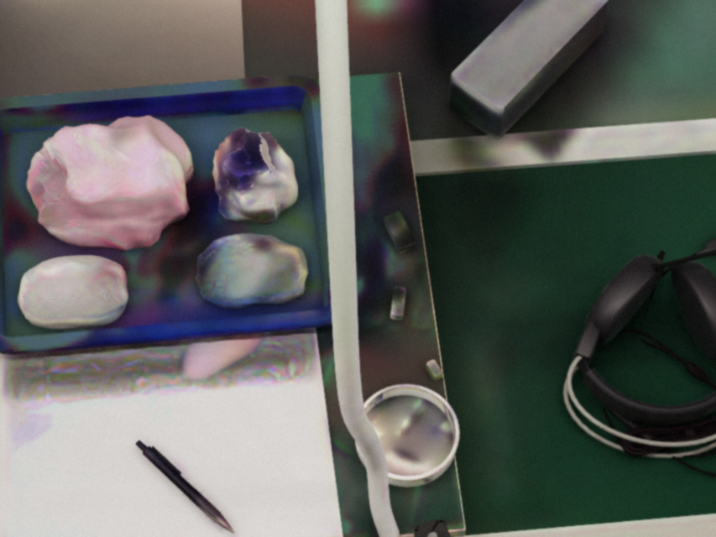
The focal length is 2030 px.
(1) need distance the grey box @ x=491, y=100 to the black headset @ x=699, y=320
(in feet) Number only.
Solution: 1.0
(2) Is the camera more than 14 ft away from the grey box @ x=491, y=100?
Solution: no
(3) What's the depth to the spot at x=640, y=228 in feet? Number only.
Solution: 6.6
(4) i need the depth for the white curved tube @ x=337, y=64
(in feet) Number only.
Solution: 3.9
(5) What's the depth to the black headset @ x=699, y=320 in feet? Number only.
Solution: 6.2
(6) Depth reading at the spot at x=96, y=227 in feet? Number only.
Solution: 6.2
